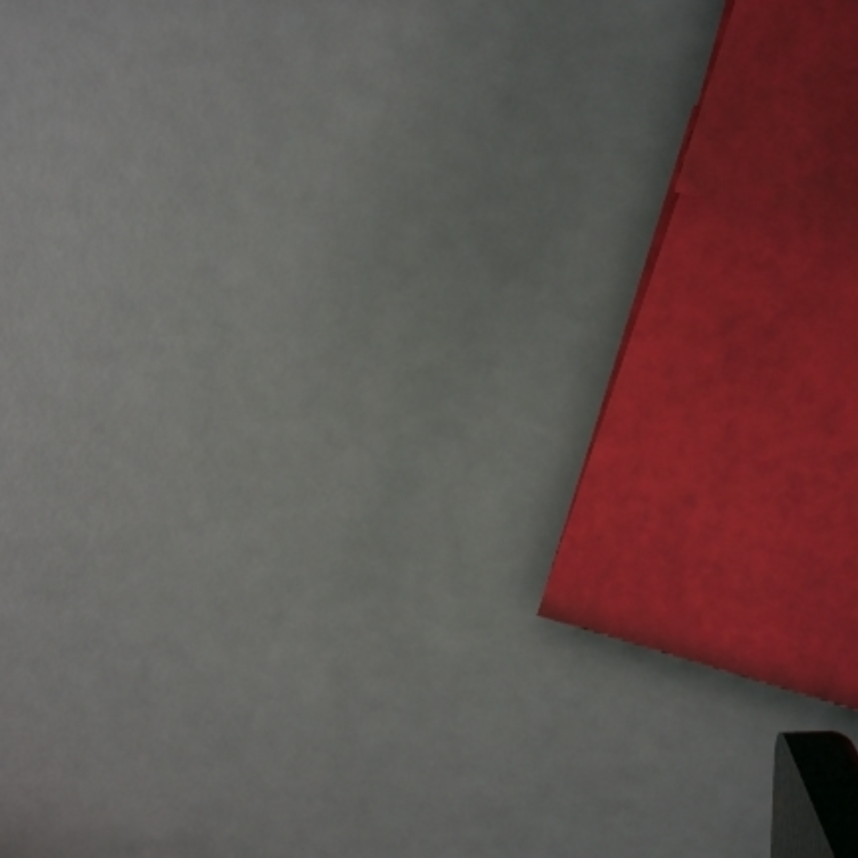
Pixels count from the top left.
From fingertips to the surface at (x=735, y=821), what's the distance?
Options: 5.5 centimetres | 3.2 centimetres | 15.8 centimetres | 9.3 centimetres
Answer: 15.8 centimetres
